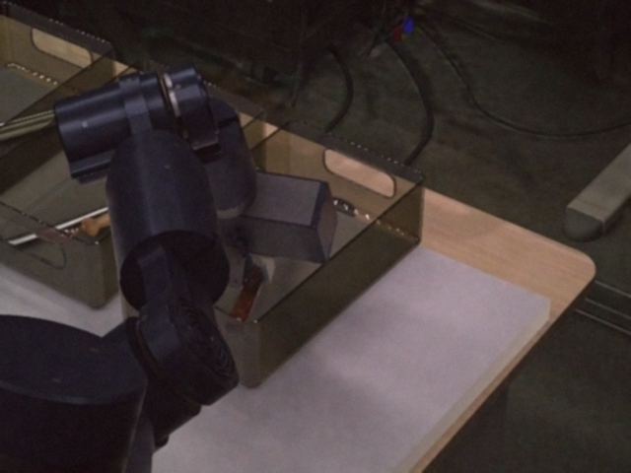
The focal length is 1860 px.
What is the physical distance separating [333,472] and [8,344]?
2.305 ft

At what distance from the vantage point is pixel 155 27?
3.202 m

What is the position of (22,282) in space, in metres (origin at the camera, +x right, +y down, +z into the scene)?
(-0.265, 0.041, 1.686)

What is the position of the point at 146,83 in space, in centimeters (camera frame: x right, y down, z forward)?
(-12.2, -11.1, 134.4)

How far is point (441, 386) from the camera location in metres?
1.574

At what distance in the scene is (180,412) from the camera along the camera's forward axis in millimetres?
1131

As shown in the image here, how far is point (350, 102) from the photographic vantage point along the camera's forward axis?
2989 mm

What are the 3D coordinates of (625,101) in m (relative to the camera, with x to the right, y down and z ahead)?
(0.498, -0.218, 2.992)

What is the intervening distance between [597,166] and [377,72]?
429 mm

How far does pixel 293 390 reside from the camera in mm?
1572

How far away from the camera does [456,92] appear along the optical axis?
3.024m

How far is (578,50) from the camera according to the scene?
311.1 cm

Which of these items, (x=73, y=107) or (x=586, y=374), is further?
(x=586, y=374)

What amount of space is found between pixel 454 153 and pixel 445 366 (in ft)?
4.343

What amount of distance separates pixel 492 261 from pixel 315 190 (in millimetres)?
305

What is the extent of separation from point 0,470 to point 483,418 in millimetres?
923

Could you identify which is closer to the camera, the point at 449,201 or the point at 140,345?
the point at 140,345

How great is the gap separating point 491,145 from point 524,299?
126.3 cm

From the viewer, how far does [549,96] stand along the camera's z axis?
300.8 cm

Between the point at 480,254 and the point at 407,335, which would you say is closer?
the point at 407,335

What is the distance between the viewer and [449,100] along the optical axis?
3006 mm

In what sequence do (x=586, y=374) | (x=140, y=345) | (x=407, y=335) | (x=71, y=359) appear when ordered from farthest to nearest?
(x=586, y=374) → (x=407, y=335) → (x=140, y=345) → (x=71, y=359)

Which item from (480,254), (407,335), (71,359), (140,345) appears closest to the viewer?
(71,359)
